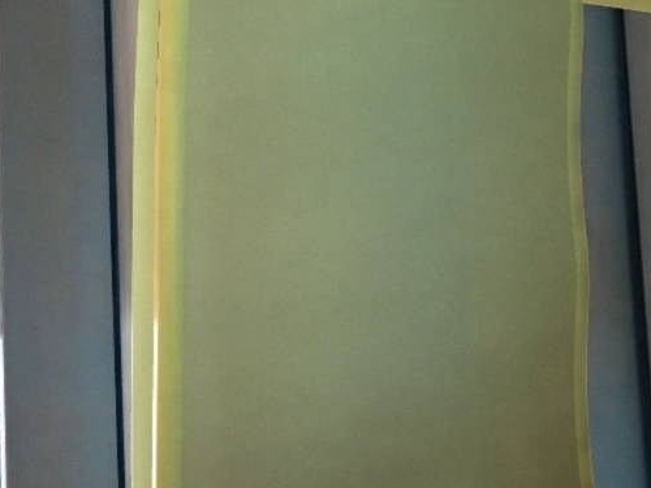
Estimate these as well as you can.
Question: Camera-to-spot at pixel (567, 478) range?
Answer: around 0.067 m

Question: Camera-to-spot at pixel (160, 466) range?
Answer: around 0.061 m

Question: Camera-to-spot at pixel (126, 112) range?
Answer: around 1.033 m

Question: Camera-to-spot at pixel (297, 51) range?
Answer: around 0.064 m

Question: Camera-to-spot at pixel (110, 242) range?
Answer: around 1.097 m

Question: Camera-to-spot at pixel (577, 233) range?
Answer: around 0.068 m

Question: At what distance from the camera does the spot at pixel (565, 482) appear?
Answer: around 0.067 m

